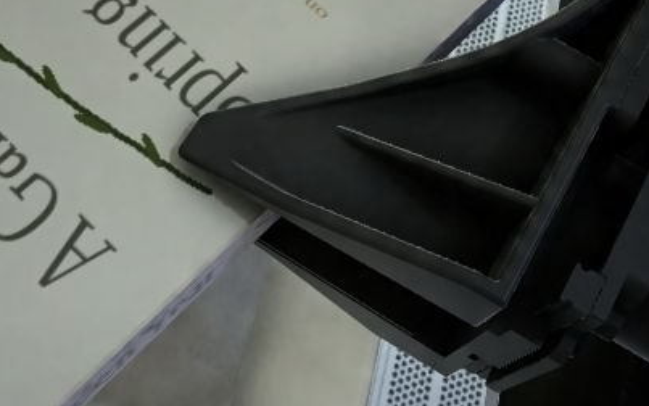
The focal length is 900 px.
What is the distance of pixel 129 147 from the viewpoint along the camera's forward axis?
20.7 centimetres

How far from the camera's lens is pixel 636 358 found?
3.539ft

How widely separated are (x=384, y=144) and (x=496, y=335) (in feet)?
0.16

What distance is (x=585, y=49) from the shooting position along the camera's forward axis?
8.71 inches

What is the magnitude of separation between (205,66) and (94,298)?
0.06 meters

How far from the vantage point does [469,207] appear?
0.20 meters

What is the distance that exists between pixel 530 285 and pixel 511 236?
0.038 feet

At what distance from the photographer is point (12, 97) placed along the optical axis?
206 mm

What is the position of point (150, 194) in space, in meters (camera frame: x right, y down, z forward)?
(-0.040, -0.002, 0.205)

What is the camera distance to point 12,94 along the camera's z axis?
206 mm

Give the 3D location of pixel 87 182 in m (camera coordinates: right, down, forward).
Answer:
(-0.054, -0.005, 0.203)

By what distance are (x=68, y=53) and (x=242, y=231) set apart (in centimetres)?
5.9

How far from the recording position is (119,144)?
20.7 centimetres

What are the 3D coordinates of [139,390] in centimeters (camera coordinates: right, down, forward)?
(-5.8, 5.8, 28.0)

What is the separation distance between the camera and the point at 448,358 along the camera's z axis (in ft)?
0.75

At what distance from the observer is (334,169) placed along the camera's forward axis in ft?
0.67
